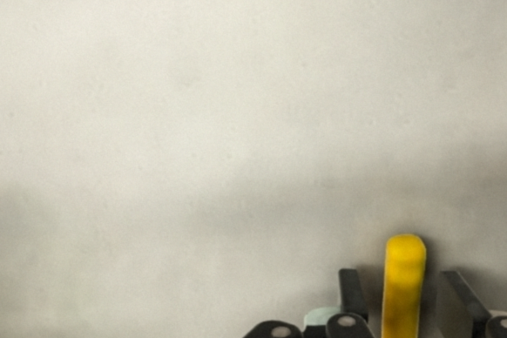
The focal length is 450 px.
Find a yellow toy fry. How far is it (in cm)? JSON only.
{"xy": [399, 300], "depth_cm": 16.6}
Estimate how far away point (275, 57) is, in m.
0.159
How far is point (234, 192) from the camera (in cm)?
17.2
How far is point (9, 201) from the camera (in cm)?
17.6
